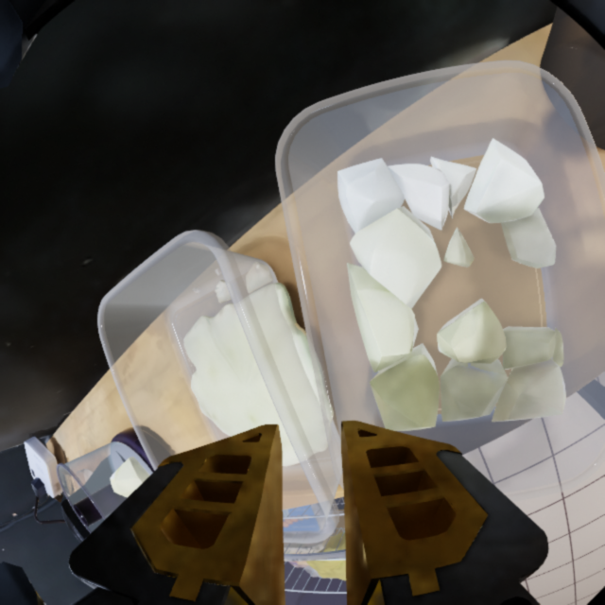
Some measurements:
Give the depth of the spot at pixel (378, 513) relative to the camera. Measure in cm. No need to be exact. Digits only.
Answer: 4
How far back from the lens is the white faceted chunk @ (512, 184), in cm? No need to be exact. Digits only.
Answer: 11
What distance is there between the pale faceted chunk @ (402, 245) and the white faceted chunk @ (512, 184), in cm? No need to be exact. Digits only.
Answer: 6
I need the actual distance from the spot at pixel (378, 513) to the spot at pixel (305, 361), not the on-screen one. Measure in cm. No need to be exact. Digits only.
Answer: 12
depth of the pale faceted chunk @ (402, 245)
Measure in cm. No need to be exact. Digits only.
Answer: 13
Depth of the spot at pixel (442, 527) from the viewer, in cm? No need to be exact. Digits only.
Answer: 4
